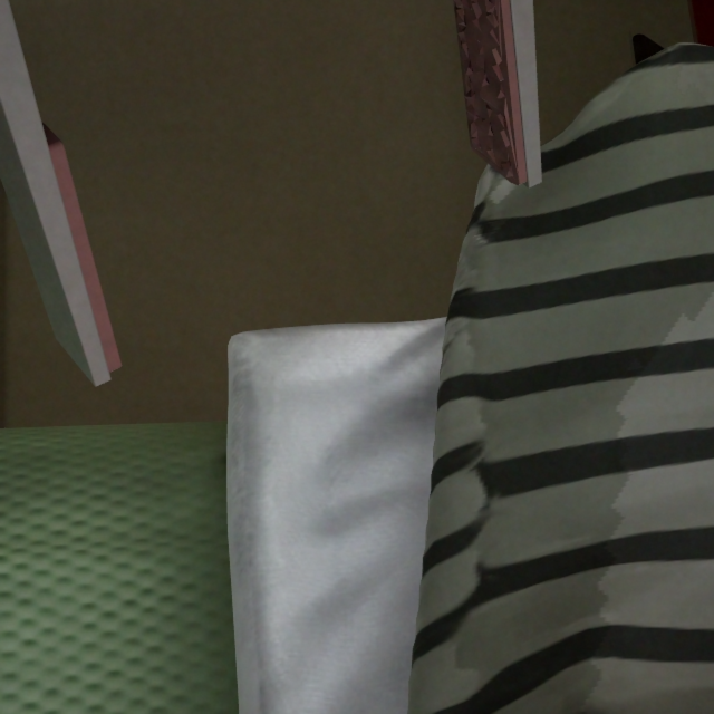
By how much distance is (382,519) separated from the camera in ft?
1.707

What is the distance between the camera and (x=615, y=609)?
1.449 ft

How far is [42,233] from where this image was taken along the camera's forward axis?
1.271 ft

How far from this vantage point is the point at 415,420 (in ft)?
1.802

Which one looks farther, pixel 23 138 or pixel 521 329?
pixel 521 329

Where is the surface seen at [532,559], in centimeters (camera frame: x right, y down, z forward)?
(3.9, 4.5, 46.5)

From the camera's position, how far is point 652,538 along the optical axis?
46.1 cm

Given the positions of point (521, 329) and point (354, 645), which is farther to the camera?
point (521, 329)

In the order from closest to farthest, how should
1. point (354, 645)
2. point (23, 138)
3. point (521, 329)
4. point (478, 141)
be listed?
point (23, 138), point (478, 141), point (354, 645), point (521, 329)

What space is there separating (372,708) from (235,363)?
0.122m

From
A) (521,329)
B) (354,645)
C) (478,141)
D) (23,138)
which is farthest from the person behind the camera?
(521,329)

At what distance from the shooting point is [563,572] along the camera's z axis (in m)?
0.457

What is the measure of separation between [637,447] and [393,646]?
0.075 metres

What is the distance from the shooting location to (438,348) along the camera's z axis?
1.850 ft

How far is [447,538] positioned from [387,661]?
0.110 ft

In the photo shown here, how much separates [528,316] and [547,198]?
1.99 inches

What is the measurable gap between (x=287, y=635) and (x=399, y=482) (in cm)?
5.7

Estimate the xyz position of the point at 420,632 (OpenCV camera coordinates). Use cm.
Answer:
(1.4, 6.2, 46.6)

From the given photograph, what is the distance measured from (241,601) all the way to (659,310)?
0.127 meters

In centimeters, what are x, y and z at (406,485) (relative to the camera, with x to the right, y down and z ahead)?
(1.3, 3.3, 52.9)

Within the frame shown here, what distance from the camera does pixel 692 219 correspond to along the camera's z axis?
1.780ft

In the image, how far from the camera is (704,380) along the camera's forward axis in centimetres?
49.8
